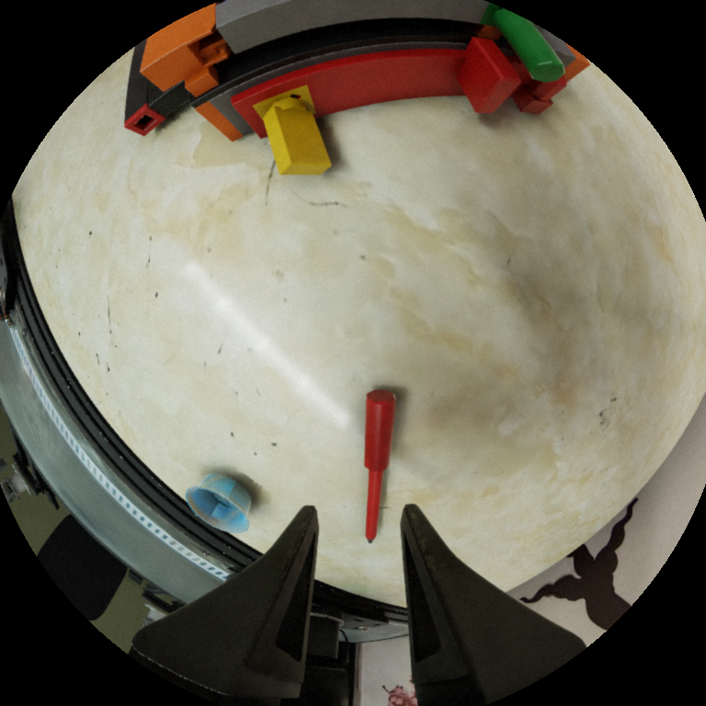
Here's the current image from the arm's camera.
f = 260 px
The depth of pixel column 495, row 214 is 9 centimetres.
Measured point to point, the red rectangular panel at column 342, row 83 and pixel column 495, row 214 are 9 centimetres apart.
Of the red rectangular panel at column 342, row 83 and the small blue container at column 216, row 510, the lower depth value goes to the red rectangular panel.
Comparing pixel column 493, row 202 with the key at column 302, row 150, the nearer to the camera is the key at column 302, row 150.
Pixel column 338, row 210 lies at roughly 10 centimetres from the camera.
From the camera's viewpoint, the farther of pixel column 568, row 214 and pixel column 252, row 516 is pixel column 252, row 516.
